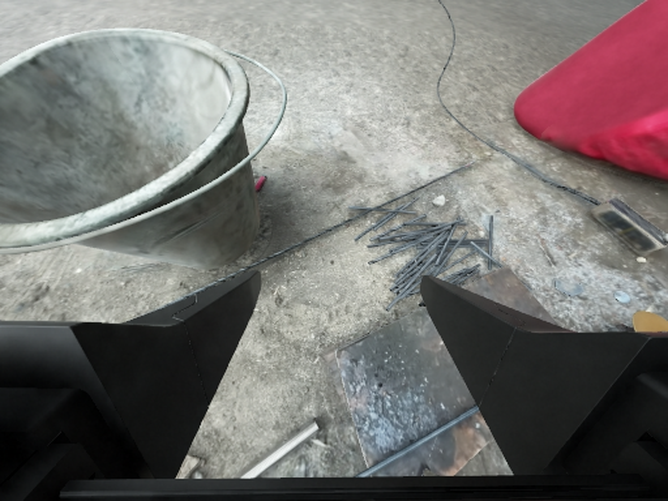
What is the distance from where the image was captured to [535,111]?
57.5 cm

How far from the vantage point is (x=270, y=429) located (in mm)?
287

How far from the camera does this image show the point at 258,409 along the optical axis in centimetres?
29.7

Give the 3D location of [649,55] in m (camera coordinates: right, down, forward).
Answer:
(0.664, -0.411, 0.429)

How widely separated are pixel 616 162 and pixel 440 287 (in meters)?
0.855

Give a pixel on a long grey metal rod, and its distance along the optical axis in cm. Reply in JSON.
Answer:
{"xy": [412, 445], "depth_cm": 23.3}

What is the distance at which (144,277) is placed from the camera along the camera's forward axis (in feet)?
1.238

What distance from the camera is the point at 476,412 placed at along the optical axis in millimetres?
257

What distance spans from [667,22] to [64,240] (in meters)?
1.003

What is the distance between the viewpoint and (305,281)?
0.384 meters

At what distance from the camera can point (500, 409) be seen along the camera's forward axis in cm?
6.6

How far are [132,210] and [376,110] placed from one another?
687 millimetres

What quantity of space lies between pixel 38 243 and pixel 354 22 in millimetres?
1275

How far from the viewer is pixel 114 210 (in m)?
0.152

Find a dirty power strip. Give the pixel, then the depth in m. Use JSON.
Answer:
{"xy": [606, 215], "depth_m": 0.460}

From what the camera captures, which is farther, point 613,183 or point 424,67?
point 424,67

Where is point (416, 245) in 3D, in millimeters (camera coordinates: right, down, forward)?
(175, -10, 430)

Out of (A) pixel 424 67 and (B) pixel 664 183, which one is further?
(A) pixel 424 67

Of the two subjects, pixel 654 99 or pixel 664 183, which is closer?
pixel 654 99

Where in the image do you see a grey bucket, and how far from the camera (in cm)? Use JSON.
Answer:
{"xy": [157, 159], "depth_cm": 37.5}

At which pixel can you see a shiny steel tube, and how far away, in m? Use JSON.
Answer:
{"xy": [286, 448], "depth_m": 0.269}
